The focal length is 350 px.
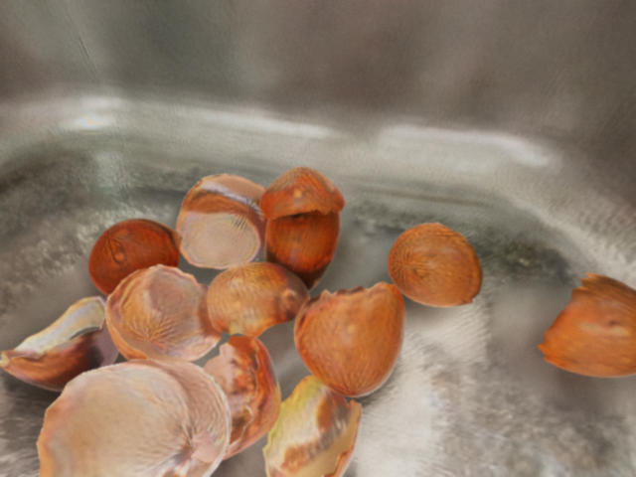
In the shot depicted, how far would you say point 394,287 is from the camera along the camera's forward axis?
135 millimetres

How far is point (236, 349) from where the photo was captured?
0.141m

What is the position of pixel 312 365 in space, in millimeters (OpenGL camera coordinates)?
(-2, -45, -125)

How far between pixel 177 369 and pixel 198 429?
0.028 meters

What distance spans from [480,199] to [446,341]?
89 millimetres

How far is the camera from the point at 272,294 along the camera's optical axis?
0.137 m

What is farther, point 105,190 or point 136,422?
point 105,190

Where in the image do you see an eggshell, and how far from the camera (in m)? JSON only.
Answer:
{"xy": [353, 347], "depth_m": 0.118}

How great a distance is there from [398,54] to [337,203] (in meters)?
0.076

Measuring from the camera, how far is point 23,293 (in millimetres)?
163

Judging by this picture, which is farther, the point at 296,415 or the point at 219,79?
the point at 219,79

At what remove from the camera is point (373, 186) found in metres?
0.208

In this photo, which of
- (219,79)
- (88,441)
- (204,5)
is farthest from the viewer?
(219,79)

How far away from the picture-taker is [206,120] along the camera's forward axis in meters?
0.202

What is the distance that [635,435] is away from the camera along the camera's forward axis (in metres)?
0.139

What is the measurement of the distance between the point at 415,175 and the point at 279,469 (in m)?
0.159

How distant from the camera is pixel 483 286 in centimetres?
17.8

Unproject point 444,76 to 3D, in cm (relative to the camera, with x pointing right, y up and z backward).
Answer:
(6.0, 7.7, -16.6)
